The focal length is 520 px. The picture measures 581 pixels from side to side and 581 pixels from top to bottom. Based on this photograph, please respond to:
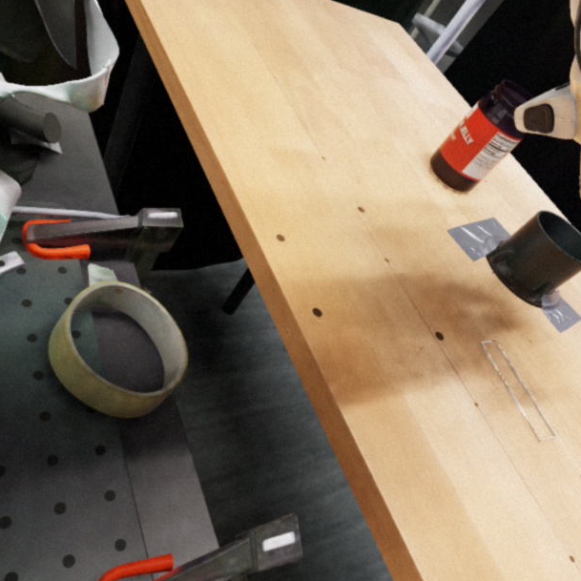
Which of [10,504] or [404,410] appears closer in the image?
[10,504]

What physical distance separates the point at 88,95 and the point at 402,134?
54.4cm

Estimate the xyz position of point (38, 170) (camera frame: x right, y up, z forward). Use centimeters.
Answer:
(-19.8, 9.5, 40.2)

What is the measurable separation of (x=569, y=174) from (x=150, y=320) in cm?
101.1

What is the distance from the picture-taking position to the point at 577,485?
18.04 inches

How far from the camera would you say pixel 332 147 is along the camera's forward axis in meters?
0.617

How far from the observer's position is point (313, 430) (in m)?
1.435

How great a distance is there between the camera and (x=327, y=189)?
0.556 metres

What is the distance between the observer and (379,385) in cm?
41.6

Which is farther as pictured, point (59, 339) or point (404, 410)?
point (404, 410)

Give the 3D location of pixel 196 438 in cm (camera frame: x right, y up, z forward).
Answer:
(-23.0, -35.8, 125.4)

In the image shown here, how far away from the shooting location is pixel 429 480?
383 millimetres

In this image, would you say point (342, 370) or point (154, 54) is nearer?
point (342, 370)

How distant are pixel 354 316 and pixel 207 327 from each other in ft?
3.490

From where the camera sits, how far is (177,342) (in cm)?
34.2

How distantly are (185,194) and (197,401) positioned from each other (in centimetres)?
52.2

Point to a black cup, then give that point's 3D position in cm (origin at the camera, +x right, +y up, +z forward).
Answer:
[542,245], at (27.4, 4.9, 58.6)

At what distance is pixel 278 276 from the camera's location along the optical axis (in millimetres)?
437

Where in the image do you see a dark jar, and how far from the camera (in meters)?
(463, 159), 0.666 meters
